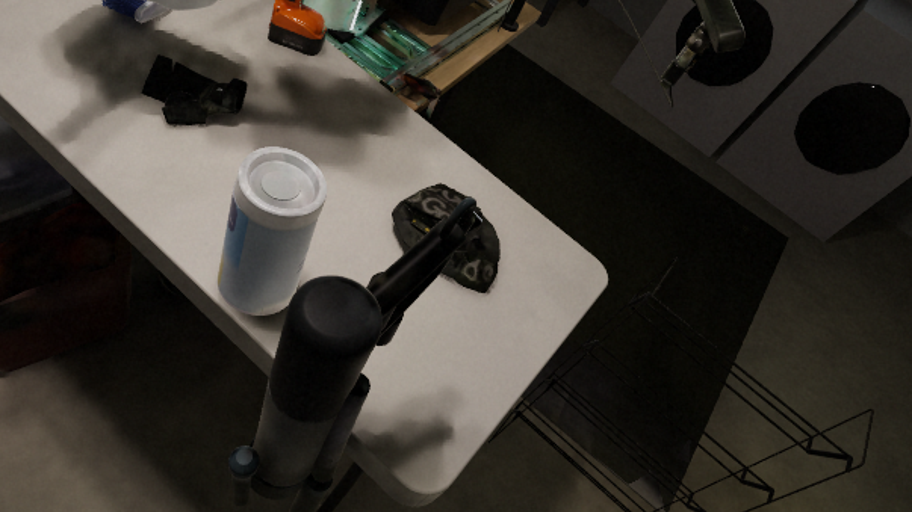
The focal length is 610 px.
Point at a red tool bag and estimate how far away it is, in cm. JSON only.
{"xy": [29, 298], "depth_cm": 134.4}
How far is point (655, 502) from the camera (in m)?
1.913
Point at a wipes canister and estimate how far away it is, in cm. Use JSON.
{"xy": [253, 249], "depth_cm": 73.4}
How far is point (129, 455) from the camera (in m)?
1.502
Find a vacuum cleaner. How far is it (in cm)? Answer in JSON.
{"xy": [319, 323], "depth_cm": 49.8}
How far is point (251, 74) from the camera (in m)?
1.136
